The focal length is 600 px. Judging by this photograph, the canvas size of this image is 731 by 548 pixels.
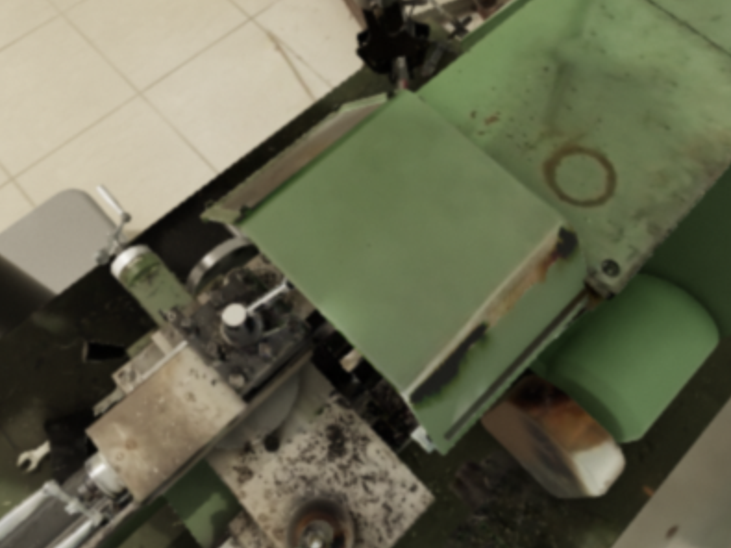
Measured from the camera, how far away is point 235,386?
40.3 centimetres

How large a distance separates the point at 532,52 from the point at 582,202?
0.375 ft

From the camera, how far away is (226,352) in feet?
1.369

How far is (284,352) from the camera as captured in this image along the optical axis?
420 mm

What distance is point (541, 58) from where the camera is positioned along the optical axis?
39.3 cm

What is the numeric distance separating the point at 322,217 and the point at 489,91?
5.93 inches

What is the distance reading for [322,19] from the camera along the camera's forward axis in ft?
6.277

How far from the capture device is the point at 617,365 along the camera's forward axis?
1.876 feet

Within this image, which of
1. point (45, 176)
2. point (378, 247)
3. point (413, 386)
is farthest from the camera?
point (45, 176)

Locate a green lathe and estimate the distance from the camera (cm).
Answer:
(559, 97), 38.2 cm

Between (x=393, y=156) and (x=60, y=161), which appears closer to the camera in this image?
(x=393, y=156)

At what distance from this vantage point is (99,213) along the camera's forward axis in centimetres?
138.2

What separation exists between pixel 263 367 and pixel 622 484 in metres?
0.473

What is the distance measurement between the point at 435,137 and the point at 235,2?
185.7 centimetres

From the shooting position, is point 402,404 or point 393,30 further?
point 393,30

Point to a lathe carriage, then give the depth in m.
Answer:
[204, 378], 0.454 m

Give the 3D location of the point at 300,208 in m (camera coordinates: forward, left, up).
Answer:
(0.320, 0.035, 0.036)

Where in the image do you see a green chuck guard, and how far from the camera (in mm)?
(458, 247), 313 mm

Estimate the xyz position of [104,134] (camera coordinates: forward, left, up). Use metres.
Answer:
(1.750, 0.769, 0.417)

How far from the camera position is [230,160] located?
1724 millimetres
